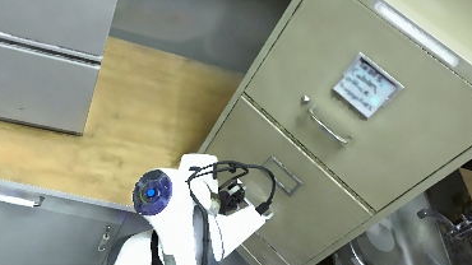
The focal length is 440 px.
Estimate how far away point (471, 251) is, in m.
1.465
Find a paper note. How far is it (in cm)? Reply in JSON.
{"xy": [361, 83], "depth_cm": 74.7}
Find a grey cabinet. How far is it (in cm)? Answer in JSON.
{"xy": [42, 249], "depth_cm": 148.9}
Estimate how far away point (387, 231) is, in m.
1.601
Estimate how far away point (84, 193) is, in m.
1.167
